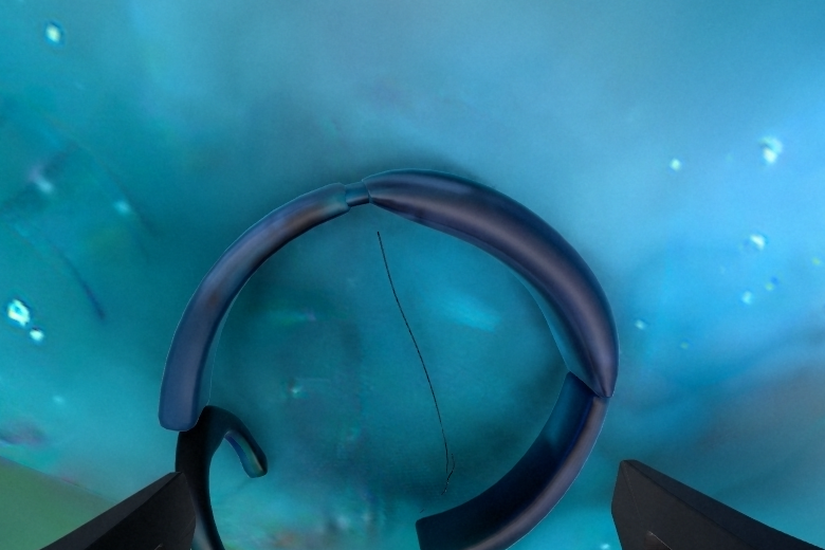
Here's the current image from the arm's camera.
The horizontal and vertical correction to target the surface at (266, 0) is 1.6 in to the left and 3.8 in up.
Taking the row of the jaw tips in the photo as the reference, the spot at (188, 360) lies above it.
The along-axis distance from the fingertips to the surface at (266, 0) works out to 4.5 in.
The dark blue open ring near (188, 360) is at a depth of 7.2 in.
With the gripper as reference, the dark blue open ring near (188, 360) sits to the left.
